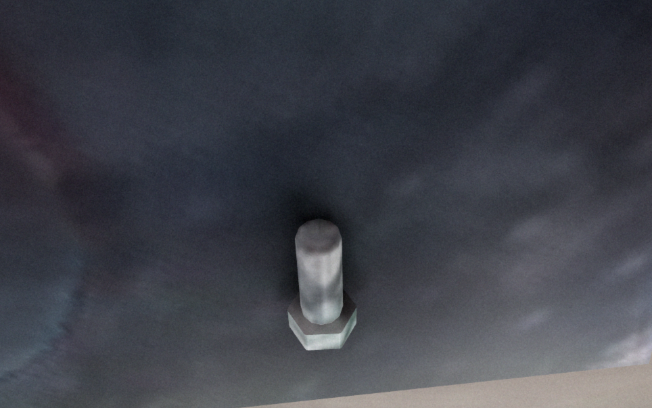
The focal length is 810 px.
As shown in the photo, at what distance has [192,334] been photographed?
13.0 centimetres

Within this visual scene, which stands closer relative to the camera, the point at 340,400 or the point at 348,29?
the point at 348,29

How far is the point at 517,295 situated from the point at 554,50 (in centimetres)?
5.0

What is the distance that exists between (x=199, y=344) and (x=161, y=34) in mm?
67

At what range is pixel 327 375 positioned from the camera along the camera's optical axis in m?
0.144

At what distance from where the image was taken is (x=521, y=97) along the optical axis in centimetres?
8.8

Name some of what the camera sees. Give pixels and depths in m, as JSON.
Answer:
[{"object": "silver bolt", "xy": [327, 319], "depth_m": 0.113}]

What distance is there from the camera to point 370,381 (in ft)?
0.482

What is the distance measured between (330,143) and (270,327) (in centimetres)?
4.6

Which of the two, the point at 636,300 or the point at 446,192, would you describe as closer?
the point at 446,192

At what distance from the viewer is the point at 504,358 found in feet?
0.463

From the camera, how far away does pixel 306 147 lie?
94mm

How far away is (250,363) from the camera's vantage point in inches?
5.47

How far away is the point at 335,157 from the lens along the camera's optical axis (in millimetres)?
95

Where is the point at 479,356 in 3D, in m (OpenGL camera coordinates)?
(0.026, -0.026, -0.140)

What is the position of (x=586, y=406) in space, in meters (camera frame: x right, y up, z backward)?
(0.056, -0.044, -0.175)

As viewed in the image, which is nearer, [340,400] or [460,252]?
[460,252]

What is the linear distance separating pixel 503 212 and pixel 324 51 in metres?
0.037
